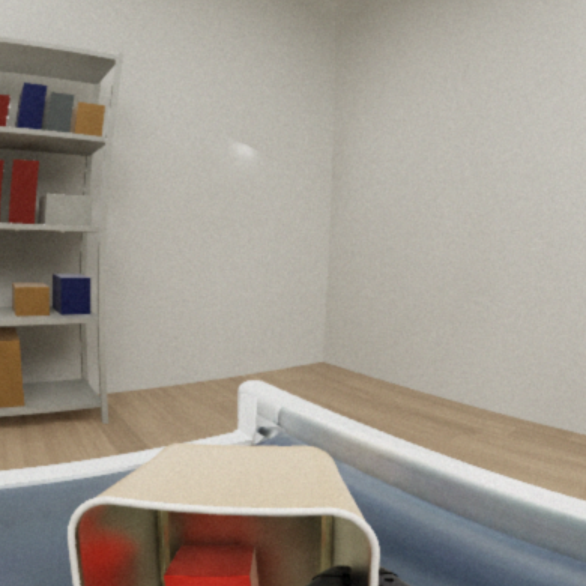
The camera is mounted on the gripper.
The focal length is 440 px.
Find out if the spot at (2, 498) is farther than 10 centimetres from the camera
Write 1 for yes and 0 for no.
1
Checking: how far is the spot at (532, 478) from my camera right now, in cm? A rough figure will do. Say it as you would aloud.
One hundred fifty-five centimetres.
What's the depth of the spot at (277, 459) in this frame, in cm? A rough figure will do. Say it as you would aloud.
Fifteen centimetres.
Looking at this photo, what's the depth of the spot at (326, 441), in cm? A rough figure will do. Say it as you would aloud.
Thirty-three centimetres.
Depth to the spot at (125, 571), please. Report lengths in cm. A rough figure will do. Say it as you would aloud.
Twelve centimetres.
What's the distance to the spot at (248, 576) from the camera position, in cm? A rough figure will do. Say it as you would aloud.
Thirteen centimetres.
Please estimate how far the spot at (532, 478) lies from the spot at (244, 580). Report lengths in cm. A rough figure will do. Say it as you would aloud.
One hundred eighty-seven centimetres.
